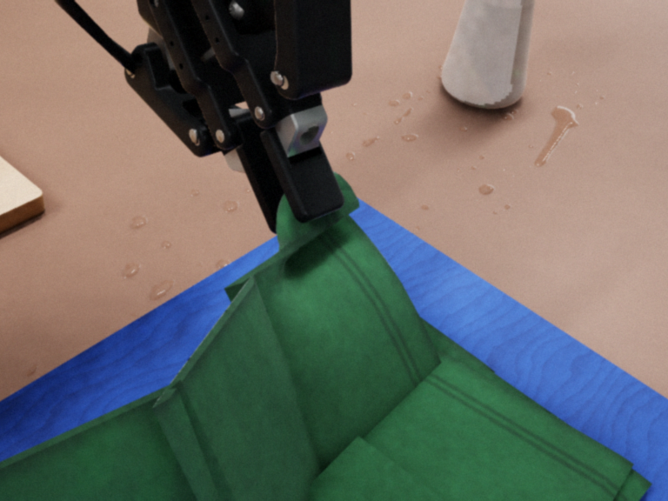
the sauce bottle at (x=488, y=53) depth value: 70.5 cm
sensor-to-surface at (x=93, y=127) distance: 67.3 cm
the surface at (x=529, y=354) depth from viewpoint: 39.2 cm
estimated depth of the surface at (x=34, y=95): 69.8 cm
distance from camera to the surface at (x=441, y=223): 62.3 cm
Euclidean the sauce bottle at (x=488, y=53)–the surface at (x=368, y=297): 40.5 cm
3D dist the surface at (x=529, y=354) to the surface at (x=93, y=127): 40.9 cm
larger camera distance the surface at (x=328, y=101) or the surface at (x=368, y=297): the surface at (x=328, y=101)
